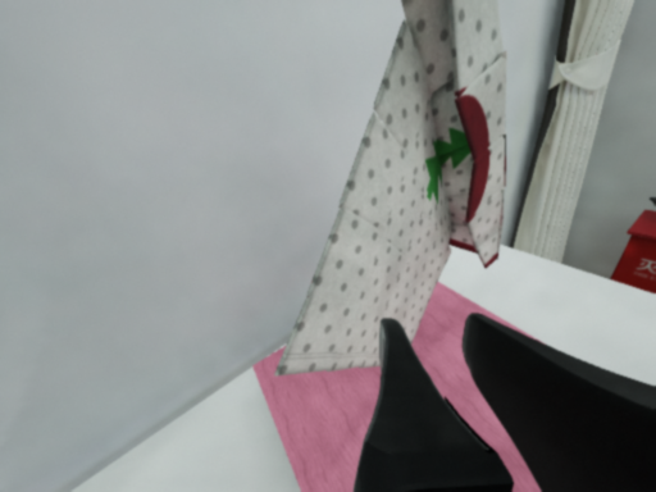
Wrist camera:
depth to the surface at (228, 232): 48.0 centimetres
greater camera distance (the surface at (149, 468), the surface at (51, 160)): The surface at (149, 468)
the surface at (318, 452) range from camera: 36.8 centimetres
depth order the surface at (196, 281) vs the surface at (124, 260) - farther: The surface at (196, 281)
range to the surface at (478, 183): 32.0 centimetres
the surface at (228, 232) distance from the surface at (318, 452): 37.1 centimetres
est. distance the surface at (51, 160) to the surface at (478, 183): 51.9 centimetres
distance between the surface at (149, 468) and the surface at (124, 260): 37.1 centimetres
